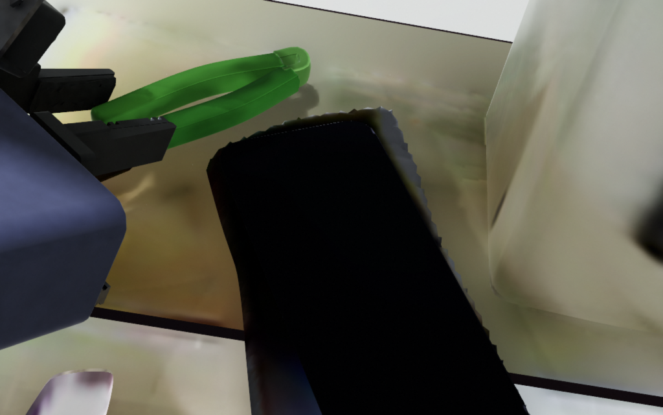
[INFO] distance camera to point (24, 310): 0.249 meters
[INFO] distance camera to the green snips near (290, 64): 0.401 meters
[INFO] distance camera to point (605, 142): 0.282 meters
[INFO] distance camera to point (22, 133): 0.269 meters
[INFO] distance camera to point (278, 19): 0.438 meters
[INFO] distance camera to point (250, 124): 0.392 meters
